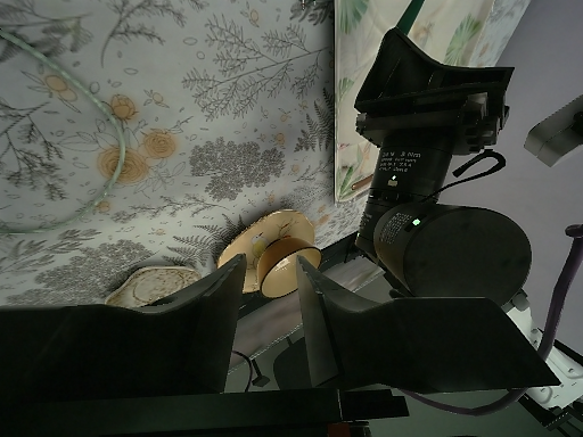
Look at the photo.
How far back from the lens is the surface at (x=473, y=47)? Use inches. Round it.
I'd estimate 13 in.
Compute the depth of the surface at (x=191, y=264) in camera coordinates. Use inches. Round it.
Looks like 13 in.
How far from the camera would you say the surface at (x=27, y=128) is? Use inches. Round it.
The depth is 6 in.
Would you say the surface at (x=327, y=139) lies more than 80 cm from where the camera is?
no
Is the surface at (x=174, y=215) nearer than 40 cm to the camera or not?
yes
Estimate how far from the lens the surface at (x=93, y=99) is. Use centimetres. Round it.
The surface at (x=93, y=99) sits about 16 cm away.
